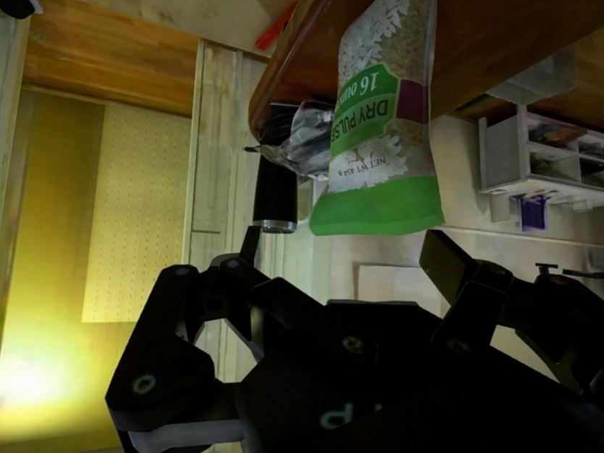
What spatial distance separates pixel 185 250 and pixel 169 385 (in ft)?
5.163

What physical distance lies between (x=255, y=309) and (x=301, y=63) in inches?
13.99

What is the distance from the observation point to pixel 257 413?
0.207ft

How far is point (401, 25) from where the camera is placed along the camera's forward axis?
0.814 feet

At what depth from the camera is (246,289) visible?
10.0 cm

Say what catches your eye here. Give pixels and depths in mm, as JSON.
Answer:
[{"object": "plastic bag", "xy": [316, 151], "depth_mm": 449}, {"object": "green white bag", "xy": [379, 63], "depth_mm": 244}]

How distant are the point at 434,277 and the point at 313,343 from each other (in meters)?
0.095

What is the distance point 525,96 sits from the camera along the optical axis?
42.26 inches

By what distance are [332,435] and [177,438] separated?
0.146 ft

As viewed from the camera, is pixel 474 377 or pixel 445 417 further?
pixel 474 377

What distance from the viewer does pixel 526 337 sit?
121 mm

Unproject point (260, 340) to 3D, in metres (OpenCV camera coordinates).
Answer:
(-0.014, 0.039, 0.100)

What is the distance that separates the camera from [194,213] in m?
1.569

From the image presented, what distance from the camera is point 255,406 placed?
0.065m

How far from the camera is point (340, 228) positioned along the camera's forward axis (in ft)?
0.933

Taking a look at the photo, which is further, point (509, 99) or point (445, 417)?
point (509, 99)

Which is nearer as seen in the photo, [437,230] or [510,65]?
[437,230]

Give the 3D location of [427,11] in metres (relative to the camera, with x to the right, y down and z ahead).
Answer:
(0.098, -0.171, 0.257)
